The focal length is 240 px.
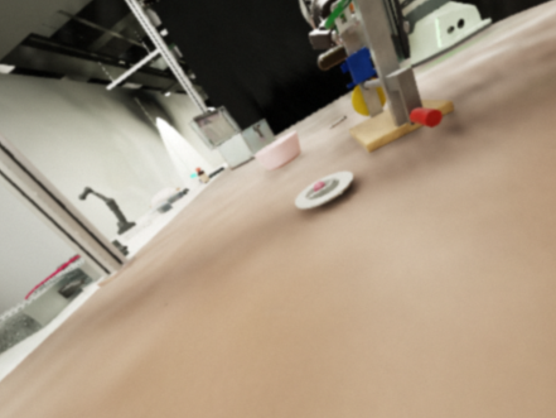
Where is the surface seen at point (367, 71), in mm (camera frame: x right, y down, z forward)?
(153, -228, 405)

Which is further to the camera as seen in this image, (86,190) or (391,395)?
(86,190)

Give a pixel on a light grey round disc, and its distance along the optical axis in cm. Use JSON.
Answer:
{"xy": [335, 183], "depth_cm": 27.6}

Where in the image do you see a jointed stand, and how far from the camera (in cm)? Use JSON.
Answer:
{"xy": [126, 225], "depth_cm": 135.8}

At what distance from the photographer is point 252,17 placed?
53.95 inches

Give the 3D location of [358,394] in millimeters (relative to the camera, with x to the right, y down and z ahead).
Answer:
(33, 75, 90)

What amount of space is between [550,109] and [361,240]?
0.194 metres

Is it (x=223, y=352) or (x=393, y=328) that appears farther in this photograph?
(x=223, y=352)

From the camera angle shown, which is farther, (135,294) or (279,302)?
(135,294)

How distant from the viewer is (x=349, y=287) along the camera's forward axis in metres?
0.141

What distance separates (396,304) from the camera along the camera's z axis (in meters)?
0.114

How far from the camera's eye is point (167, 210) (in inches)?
43.66

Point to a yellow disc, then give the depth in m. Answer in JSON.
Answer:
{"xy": [359, 106], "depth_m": 0.446}

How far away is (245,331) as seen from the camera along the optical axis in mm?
159

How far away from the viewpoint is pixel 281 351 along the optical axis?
12.8 centimetres

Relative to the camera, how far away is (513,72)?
299mm

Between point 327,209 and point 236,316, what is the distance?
0.138 metres

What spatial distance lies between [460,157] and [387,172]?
2.59 inches

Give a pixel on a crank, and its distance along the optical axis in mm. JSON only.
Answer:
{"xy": [393, 80], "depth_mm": 262}

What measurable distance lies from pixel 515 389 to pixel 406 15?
3.277 feet

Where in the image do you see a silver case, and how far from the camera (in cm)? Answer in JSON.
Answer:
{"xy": [216, 133], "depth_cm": 119.5}

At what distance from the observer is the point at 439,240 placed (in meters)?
0.134
